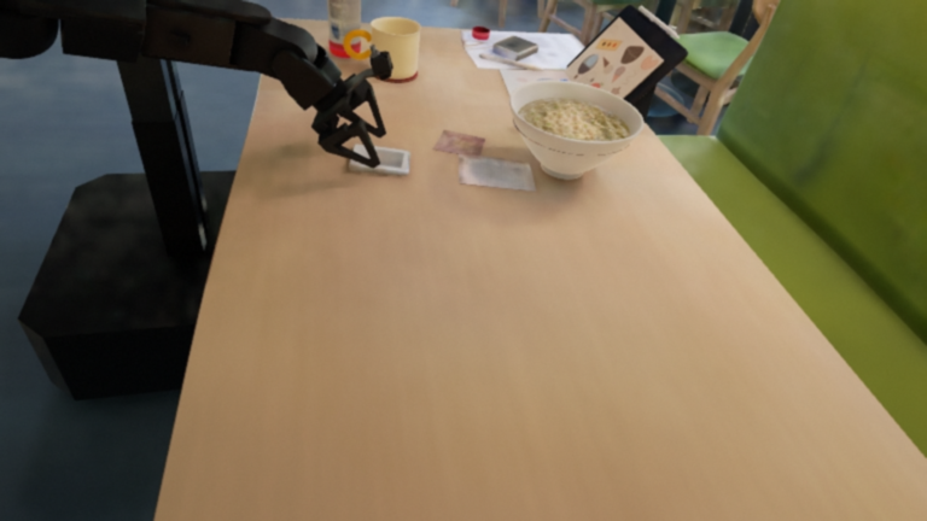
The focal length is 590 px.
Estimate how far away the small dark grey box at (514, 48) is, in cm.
128.9
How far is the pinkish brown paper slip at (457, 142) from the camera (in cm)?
99.6
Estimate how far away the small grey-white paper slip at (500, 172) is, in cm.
92.8
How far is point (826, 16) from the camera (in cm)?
139.4
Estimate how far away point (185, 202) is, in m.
1.317
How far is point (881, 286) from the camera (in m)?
1.252
